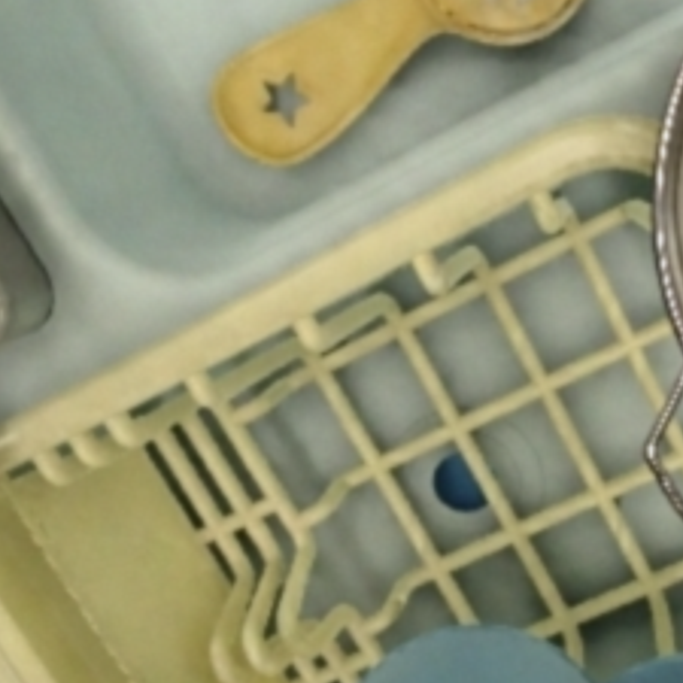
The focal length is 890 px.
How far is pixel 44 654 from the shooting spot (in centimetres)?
20.7

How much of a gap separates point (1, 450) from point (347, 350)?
82 mm

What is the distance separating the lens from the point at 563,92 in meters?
0.157

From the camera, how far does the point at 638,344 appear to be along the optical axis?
0.700ft

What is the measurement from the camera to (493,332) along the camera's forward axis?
23.4cm

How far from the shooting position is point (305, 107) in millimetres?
222

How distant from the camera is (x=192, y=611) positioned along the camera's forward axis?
225 millimetres

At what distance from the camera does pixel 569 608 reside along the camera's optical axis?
0.810 feet

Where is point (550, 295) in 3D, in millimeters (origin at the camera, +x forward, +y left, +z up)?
(227, -55, 12)

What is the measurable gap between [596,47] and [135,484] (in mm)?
152

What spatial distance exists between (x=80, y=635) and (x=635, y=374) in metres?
0.145

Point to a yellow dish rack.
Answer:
(53, 626)

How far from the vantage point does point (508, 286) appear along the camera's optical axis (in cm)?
23.0

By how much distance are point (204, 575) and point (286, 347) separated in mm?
63

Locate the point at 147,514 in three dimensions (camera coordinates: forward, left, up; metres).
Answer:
(0.227, 0.045, -0.042)
